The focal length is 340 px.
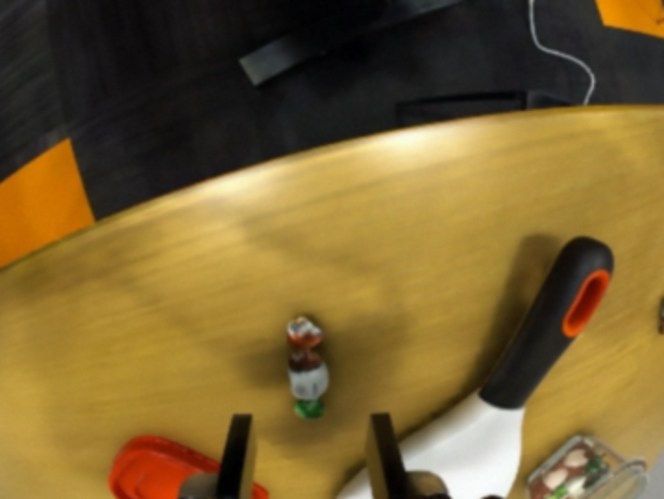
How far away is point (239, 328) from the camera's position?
161 mm

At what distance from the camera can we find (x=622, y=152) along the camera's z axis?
0.15 metres

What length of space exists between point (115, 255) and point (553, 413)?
1.023ft

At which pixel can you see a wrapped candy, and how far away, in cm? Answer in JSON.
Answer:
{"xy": [307, 383], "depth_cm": 15.4}

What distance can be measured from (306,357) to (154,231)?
3.70 inches

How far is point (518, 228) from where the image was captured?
15.9 cm

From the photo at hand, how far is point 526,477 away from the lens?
225 millimetres

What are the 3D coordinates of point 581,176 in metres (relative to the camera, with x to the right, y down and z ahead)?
(0.142, -0.043, 0.154)

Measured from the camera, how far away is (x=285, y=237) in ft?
0.49

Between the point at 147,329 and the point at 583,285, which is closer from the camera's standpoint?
the point at 583,285

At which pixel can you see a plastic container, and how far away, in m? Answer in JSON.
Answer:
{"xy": [576, 486], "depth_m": 0.167}

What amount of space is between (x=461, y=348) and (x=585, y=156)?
0.433 ft

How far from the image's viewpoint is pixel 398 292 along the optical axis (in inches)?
6.40

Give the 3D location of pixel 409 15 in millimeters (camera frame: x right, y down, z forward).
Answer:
(199, -565, 674)

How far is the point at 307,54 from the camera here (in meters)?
0.69

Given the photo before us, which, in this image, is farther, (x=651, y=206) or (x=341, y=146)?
(x=651, y=206)

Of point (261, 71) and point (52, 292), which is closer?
point (52, 292)

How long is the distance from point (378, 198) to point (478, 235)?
2.16 inches

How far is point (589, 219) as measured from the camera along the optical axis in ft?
0.53
